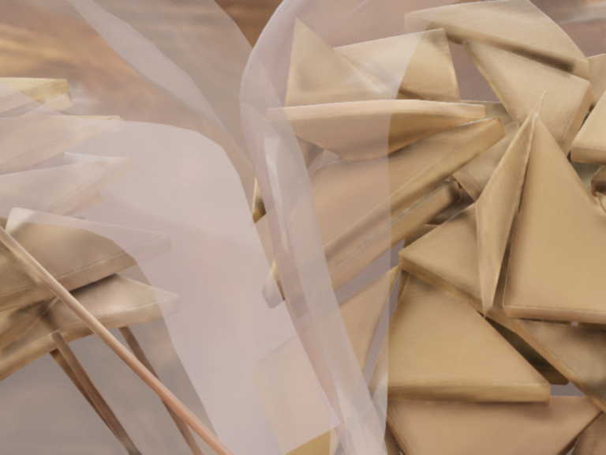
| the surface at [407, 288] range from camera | 521 millimetres |
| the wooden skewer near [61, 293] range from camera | 490 millimetres |
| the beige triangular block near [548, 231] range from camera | 498 millimetres |
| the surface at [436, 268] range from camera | 516 millimetres |
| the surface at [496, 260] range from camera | 496 millimetres |
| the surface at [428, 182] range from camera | 520 millimetres |
